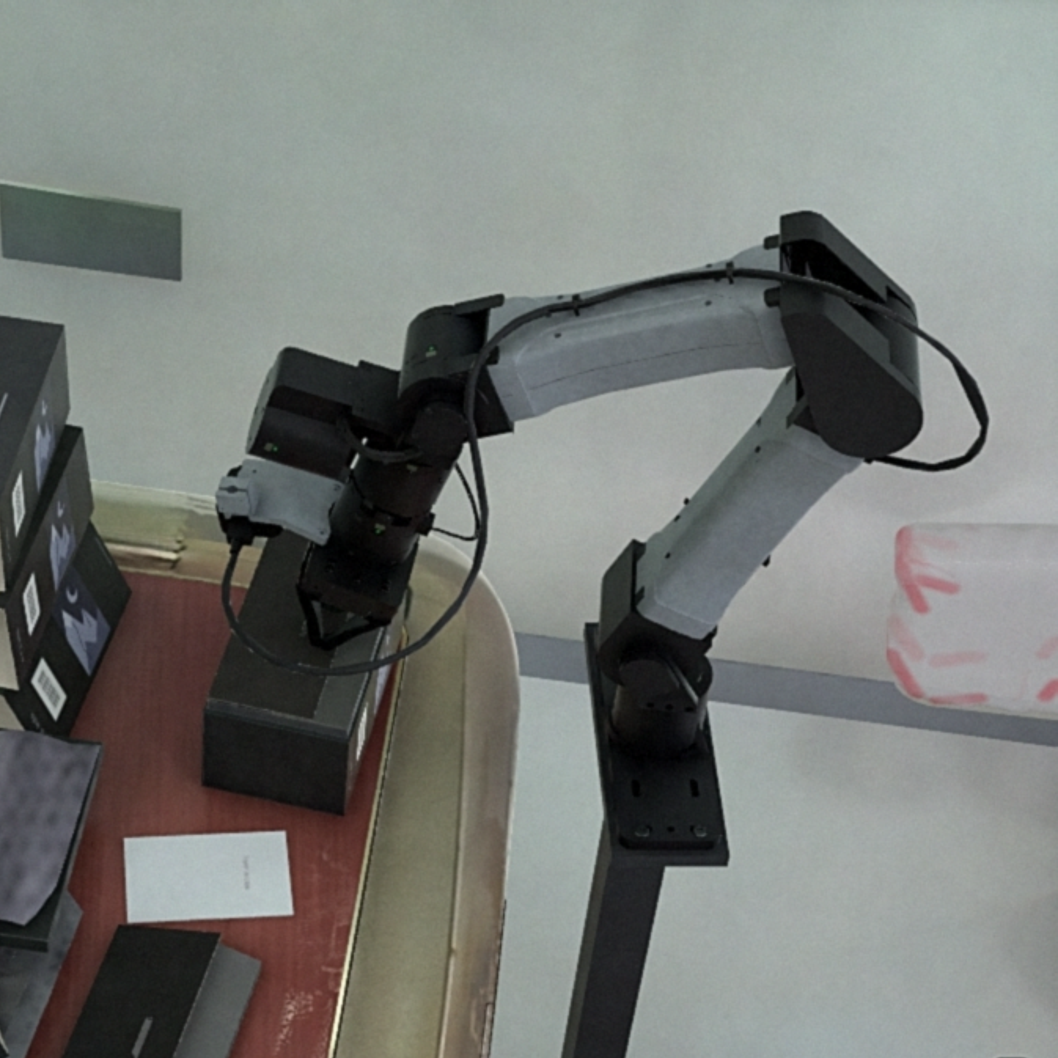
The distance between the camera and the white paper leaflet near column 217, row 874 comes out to 1.77 metres.
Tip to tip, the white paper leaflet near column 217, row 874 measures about 0.11 metres.
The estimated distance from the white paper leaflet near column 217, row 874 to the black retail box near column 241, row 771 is 0.08 metres.
